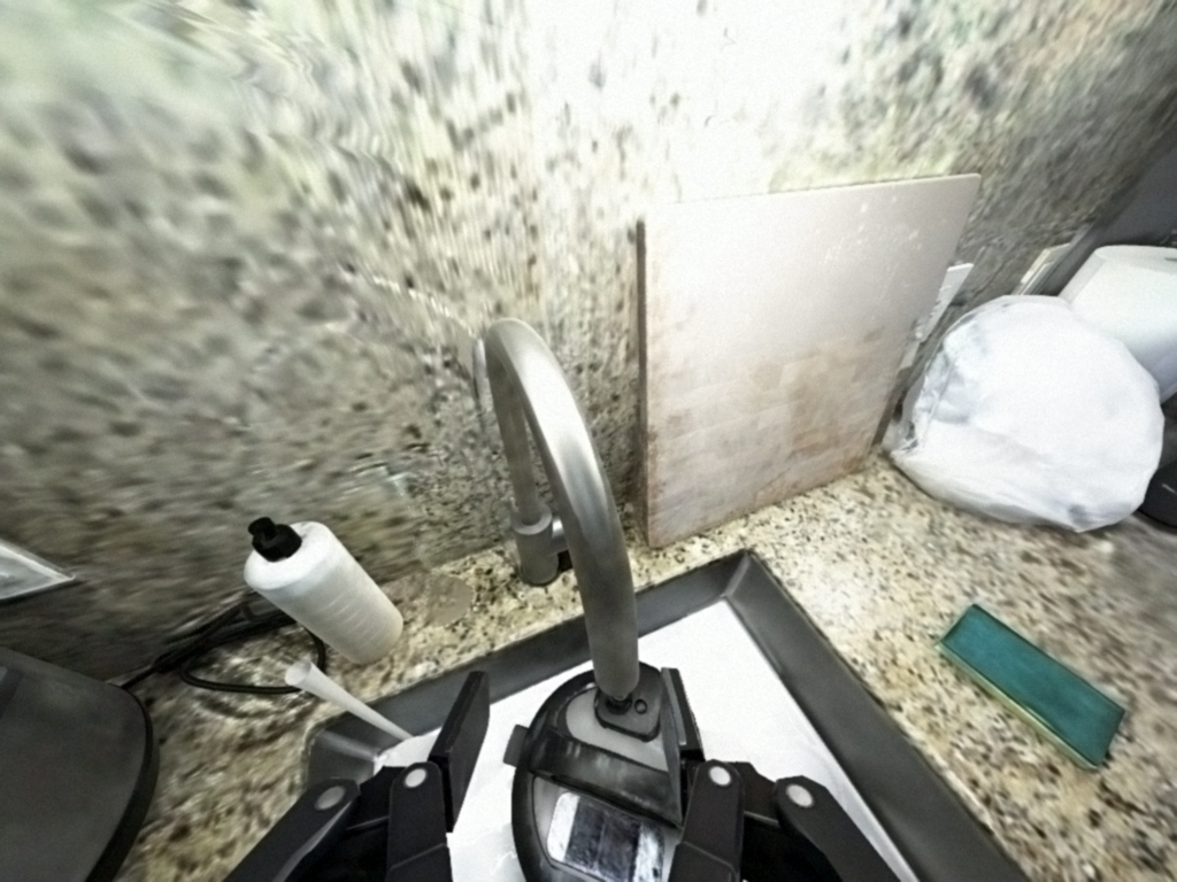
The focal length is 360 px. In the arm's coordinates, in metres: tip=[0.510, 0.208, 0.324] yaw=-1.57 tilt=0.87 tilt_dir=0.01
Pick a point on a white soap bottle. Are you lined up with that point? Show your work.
White soap bottle: at (368, 623)
Spot straight below the gripper: (588, 781)
Gap right in the image ≈ -0.208 m
Gap up in the image ≈ 0.101 m
Image right, in the arm's axes = (cos(yaw), sin(yaw)) = (cos(-1.57), sin(-1.57)) = (0.001, -1.000)
Image up, in the arm's axes = (-sin(yaw), cos(yaw)) = (1.000, 0.001)
Move = gap right × image right + gap up × image up = -0.208 × (0.001, -1.000) + 0.101 × (1.000, 0.001) = (0.101, 0.208) m
Goal = tip + move = (0.510, 0.208) + (0.101, 0.208) = (0.611, 0.416) m
Distance to move = √(0.101² + 0.208²) = 0.231 m
Lined up (within 0.02 m)? 0.231 ≥ 0.02, so no
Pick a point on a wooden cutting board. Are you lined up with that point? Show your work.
Wooden cutting board: at (776, 404)
Spot straight below the gripper: (588, 781)
Gap right in the image ≈ 0.225 m
Gap up in the image ≈ 0.305 m
Image right, in the arm's axes = (cos(yaw), sin(yaw)) = (cos(-1.57), sin(-1.57)) = (0.001, -1.000)
Image up, in the arm's axes = (-sin(yaw), cos(yaw)) = (1.000, 0.001)
Move = gap right × image right + gap up × image up = 0.225 × (0.001, -1.000) + 0.305 × (1.000, 0.001) = (0.305, -0.225) m
Goal = tip + move = (0.510, 0.208) + (0.305, -0.225) = (0.815, -0.017) m
Distance to move = √(0.305² + (-0.225)²) = 0.379 m
Lined up (within 0.02 m)? 0.379 ≥ 0.02, so no
